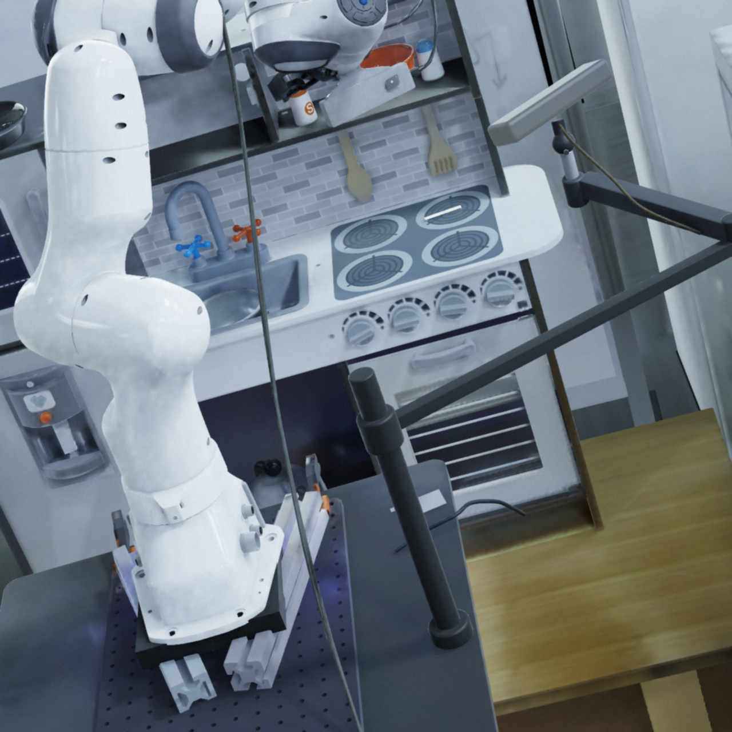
Find the distance between the faucet at x=171, y=206 and the camera. (in m)
2.71 meters, roughly.

Determine whether the wooden turner at x=446, y=161 is positioned at a distance of less than 2 meters from the camera.
no

How far away from the viewer does the wooden spoon at x=363, y=188 sit in m?
It's about 2.82 meters away.

I'd like to know the distance between the wooden spoon at x=363, y=188 and the faucet at x=171, y=206. (in m)
My estimate is 0.31 meters.

What is the distance between the camera and the spot at x=200, y=418 in m?
Looks like 2.02 meters.

What's the distance to the spot at x=612, y=201 from the camera position in m?
The spot at x=612, y=201 sits about 2.10 meters away.

Give me the range from the camera to the spot at x=536, y=354. (in m)
I'd say 1.89 meters.

Is the spot at x=80, y=442 or is the spot at x=138, y=314 the farther one from the camera?
The spot at x=80, y=442 lies farther out.

